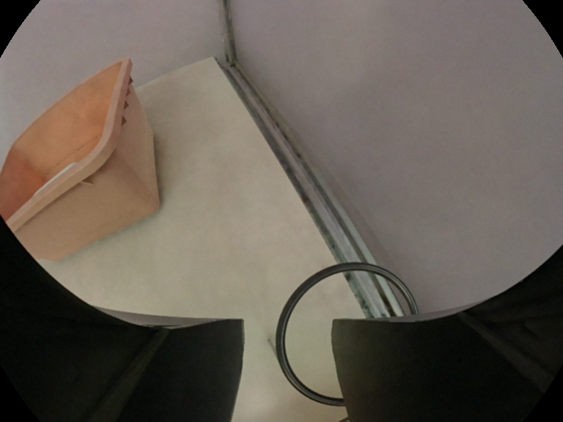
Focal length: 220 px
(1) how far is it the pink plastic bin at <66, 221> to the black ring at <276, 349>
[centimetres] Roughly is fine.
Solution: 26
(2) Judge whether the black ring at <276, 349> lies more than 7.5 centimeters away from the camera. Write 1 for yes and 0 for no.
Solution: 1
(3) How far into the scene is the pink plastic bin at <66, 221>, counting from the camera, in centimetres? Roughly is fine.
Solution: 17
(4) What's the extra depth of the surface at <226, 221> beyond the surface at <314, 363>, in centimetres? Roughly is fine.
Solution: 6
(5) Kindly provide the distance between the surface at <255, 141> and the surface at <76, 138>. [centimetres] Roughly is fine.
Solution: 32
(6) How far is the surface at <297, 278> from me, looking through this camera, in centimetres? Roughly is fine.
Solution: 23
